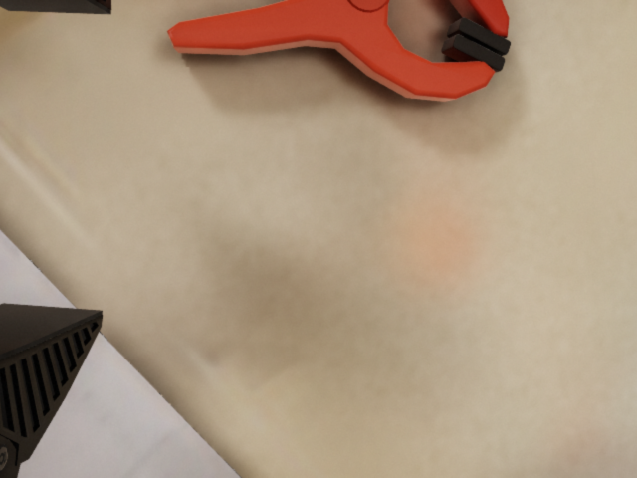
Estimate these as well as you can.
distance camera to the orange spring clamp seen at <369, 37> ... 0.253 m
pixel <310, 183> camera range ... 0.272 m
pixel <519, 389> z distance from camera ... 0.299 m
pixel <301, 437> depth estimate ... 0.277 m
pixel <35, 129> vs pixel <617, 294> nearer camera ... pixel <35, 129>
